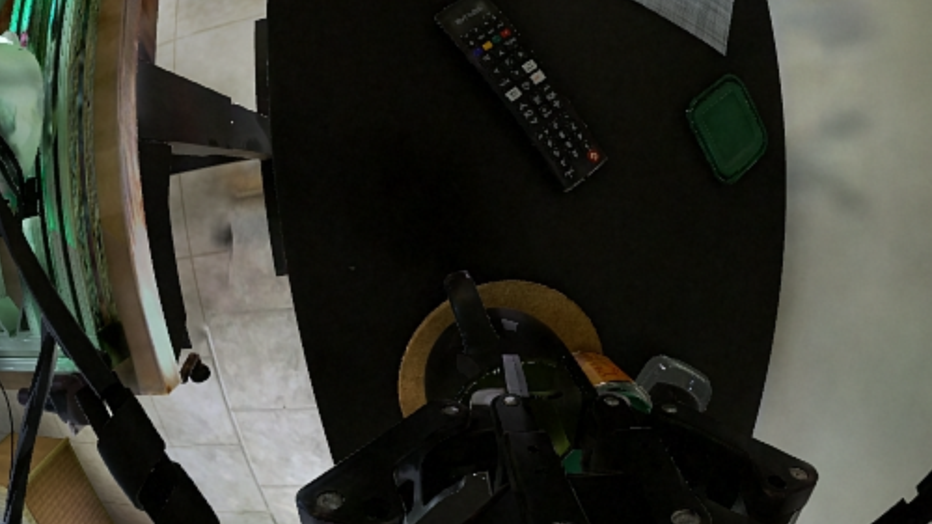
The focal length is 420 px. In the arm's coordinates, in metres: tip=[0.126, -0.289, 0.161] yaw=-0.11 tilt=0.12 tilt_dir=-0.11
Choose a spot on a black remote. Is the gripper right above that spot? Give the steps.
Black remote: at (513, 88)
Going straight down, the gripper lands at: (473, 280)
Error right in the picture ≈ 0.015 m
Error up in the picture ≈ 0.148 m
Picture right, in the arm's axes = (cos(yaw), sin(yaw)) = (cos(-0.11), sin(-0.11)) = (0.994, -0.110)
Picture up, in the arm's axes = (-sin(yaw), cos(yaw)) = (0.110, 0.994)
Move = error right · picture right + error up · picture up = 0.015 · (0.994, -0.110) + 0.148 · (0.110, 0.994) = (0.031, 0.145) m
Goal = tip + move = (0.126, -0.289) + (0.031, 0.145) = (0.157, -0.144) m
Distance to move = √(0.031² + 0.145²) = 0.148 m
Lined up (within 0.02 m)? 0.148 ≥ 0.02, so no
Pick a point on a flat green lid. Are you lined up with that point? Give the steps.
Flat green lid: at (727, 112)
Going straight down, the gripper lands at: (473, 280)
Error right in the picture ≈ 0.232 m
Error up in the picture ≈ 0.173 m
Picture right, in the arm's axes = (cos(yaw), sin(yaw)) = (cos(-0.11), sin(-0.11)) = (0.994, -0.110)
Picture up, in the arm's axes = (-sin(yaw), cos(yaw)) = (0.110, 0.994)
Move = error right · picture right + error up · picture up = 0.232 · (0.994, -0.110) + 0.173 · (0.110, 0.994) = (0.250, 0.146) m
Goal = tip + move = (0.126, -0.289) + (0.250, 0.146) = (0.376, -0.143) m
Distance to move = √(0.250² + 0.146²) = 0.290 m
Lined up (within 0.02 m)? 0.290 ≥ 0.02, so no
